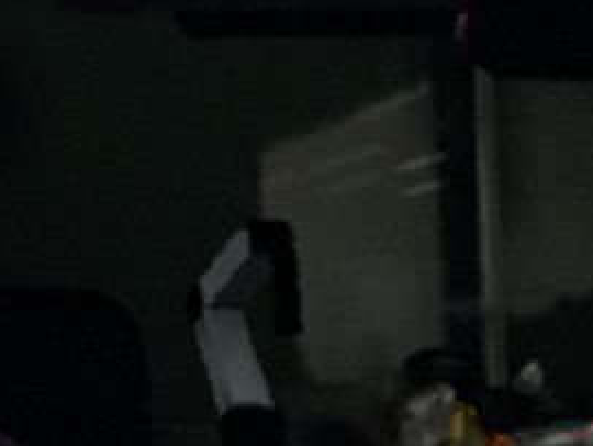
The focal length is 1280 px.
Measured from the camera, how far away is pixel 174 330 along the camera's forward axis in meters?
0.08

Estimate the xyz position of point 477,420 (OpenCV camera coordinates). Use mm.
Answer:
(12, 13, 84)

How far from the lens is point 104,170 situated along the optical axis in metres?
0.07

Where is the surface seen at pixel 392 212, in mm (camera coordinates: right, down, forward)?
(6, -1, 75)

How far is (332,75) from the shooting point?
70 millimetres

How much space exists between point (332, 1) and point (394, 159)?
0.01 meters

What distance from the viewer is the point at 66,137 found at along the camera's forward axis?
7.3 cm

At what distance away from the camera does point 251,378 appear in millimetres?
83

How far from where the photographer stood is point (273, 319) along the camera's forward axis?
0.262 feet

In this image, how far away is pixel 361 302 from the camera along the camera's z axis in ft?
0.26

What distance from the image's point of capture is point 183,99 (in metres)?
0.07

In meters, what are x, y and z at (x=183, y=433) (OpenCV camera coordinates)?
(-0.007, 0.014, 0.086)

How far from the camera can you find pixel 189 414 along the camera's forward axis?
0.09 metres
